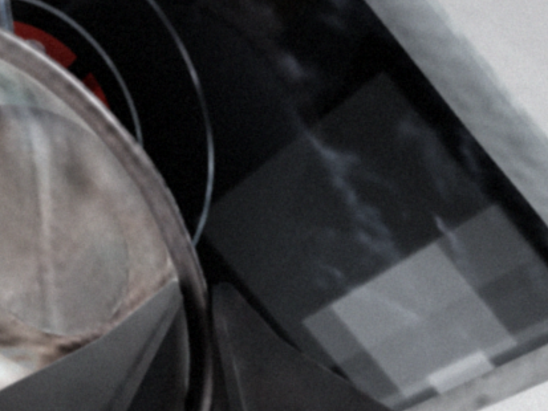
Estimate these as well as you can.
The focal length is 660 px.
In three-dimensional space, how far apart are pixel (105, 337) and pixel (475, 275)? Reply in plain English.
It comes to 7.8 cm.

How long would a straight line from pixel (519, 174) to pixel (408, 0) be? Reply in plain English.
3.5 cm or so.

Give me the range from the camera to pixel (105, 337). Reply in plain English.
It's 6.7 cm away.

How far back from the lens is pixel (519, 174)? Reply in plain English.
Estimated at 11.5 cm.

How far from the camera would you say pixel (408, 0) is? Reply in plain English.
Maybe 11.0 cm.

